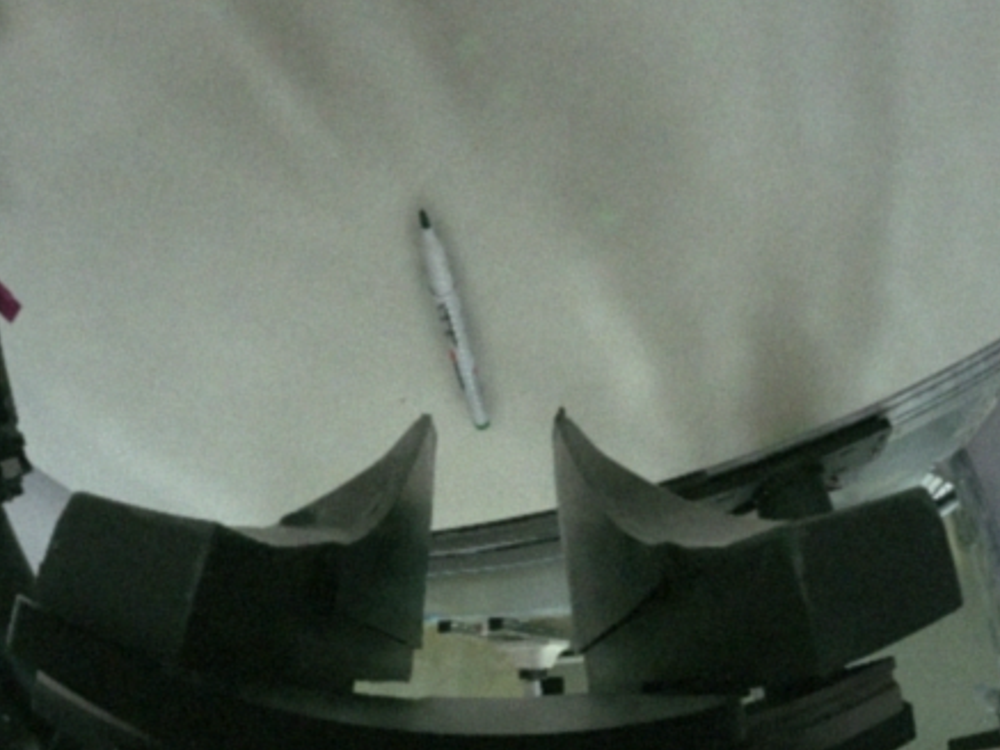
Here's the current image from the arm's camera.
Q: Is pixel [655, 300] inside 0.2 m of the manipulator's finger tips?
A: yes
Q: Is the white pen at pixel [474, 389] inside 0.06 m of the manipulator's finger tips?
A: no
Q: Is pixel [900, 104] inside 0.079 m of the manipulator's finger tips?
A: no
